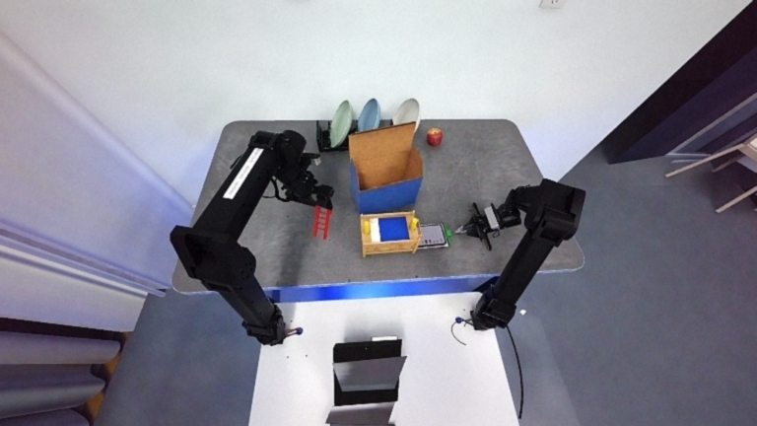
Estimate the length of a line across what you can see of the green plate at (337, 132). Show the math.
Physical span ≈ 19.4 cm
Edges: (333, 147), (348, 101)
Apparent span = sqrt((348 - 333)^2 + (147 - 101)^2) = 48 px
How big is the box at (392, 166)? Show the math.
Physical span ≈ 23.6 cm
Edges: (350, 174), (422, 162)
Apparent span = sqrt((422 - 350)^2 + (174 - 162)^2) = 73 px
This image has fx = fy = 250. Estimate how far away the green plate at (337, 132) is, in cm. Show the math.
Depth = focal length * physical span / apparent span = 250 * 19.4 / 48 = 101.0 cm
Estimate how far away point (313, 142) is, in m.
1.098
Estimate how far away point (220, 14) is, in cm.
80.4
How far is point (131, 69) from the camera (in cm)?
92.6
